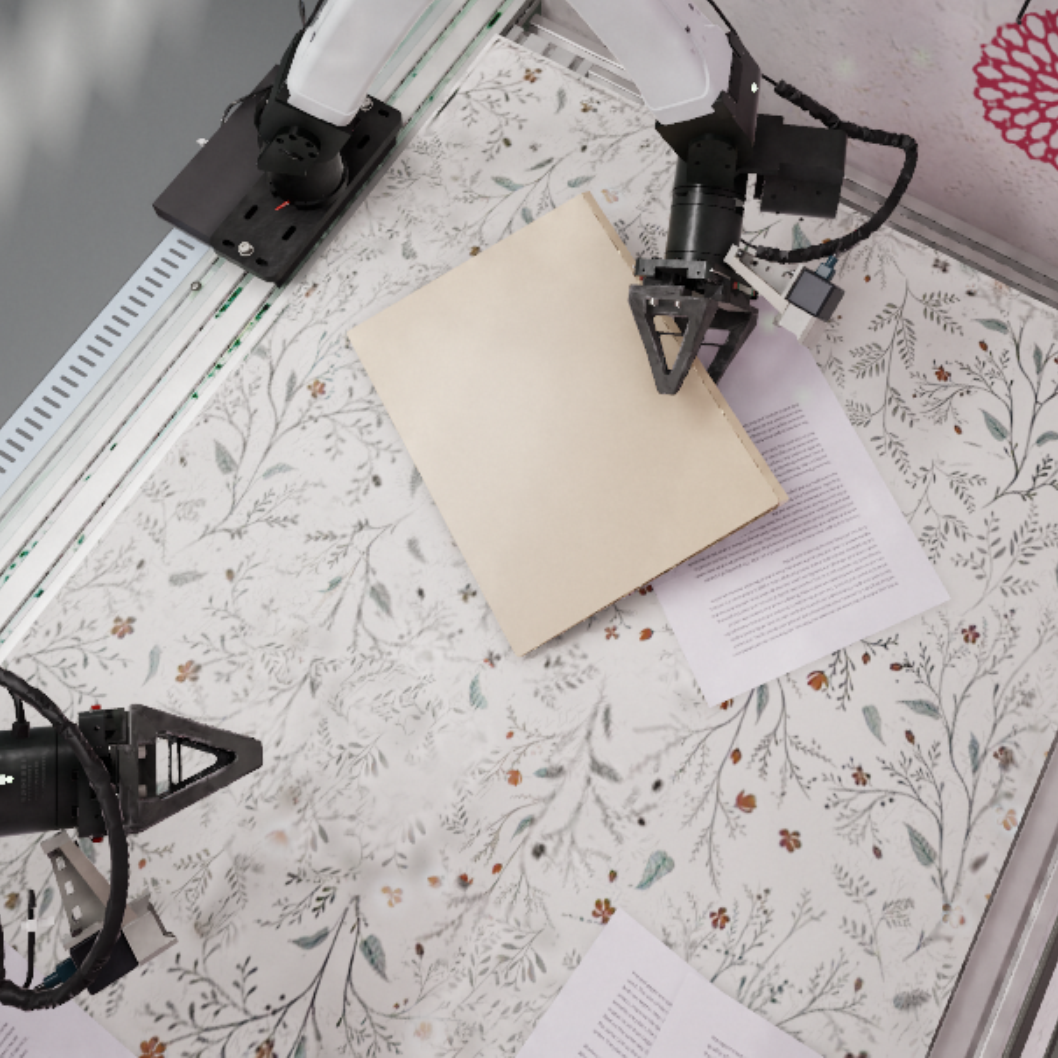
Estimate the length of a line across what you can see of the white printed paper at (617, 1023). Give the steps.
Physical size: about 6.8 cm
Opposite edges: (567, 982), (649, 1049)
Apparent size = sqrt((649 - 567)^2 + (1049 - 982)^2) = 106 px
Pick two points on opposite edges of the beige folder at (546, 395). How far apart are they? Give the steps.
Physical size: about 31.1 cm
Opposite edges: (467, 259), (653, 579)
Apparent size = sqrt((653 - 467)^2 + (579 - 259)^2) = 370 px
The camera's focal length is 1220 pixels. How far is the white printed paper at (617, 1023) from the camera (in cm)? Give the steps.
Distance from the camera = focal length * physical size / apparent size = 1220 * 6.8 / 106 = 78.3 cm
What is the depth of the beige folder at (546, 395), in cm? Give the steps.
Distance from the camera = focal length * physical size / apparent size = 1220 * 31.1 / 370 = 102.5 cm
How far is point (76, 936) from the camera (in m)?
0.660
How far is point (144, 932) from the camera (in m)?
0.667
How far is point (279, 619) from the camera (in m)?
0.928
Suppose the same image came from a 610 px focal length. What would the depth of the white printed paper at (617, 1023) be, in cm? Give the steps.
Distance from the camera = focal length * physical size / apparent size = 610 * 6.8 / 106 = 39.1 cm
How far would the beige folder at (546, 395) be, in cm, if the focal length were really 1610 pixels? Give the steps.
Distance from the camera = focal length * physical size / apparent size = 1610 * 31.1 / 370 = 135.3 cm
